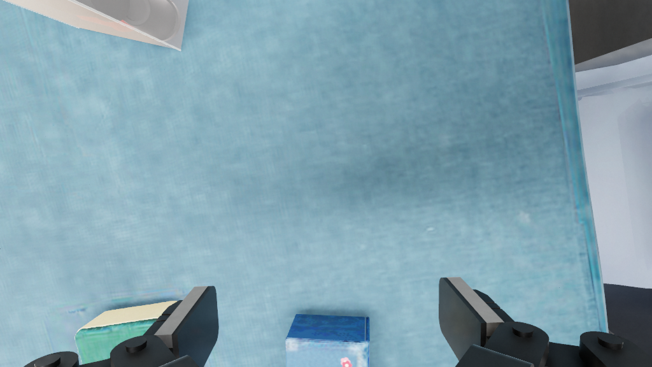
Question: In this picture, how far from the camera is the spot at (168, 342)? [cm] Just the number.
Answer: 10.3

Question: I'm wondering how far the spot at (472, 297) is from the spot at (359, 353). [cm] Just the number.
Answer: 13.3

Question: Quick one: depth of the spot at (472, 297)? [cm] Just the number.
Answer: 12.0

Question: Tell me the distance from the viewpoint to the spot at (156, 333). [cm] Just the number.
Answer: 10.4

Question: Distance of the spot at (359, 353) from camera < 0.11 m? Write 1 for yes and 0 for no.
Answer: 0

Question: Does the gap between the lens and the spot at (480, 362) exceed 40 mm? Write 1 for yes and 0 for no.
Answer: 1

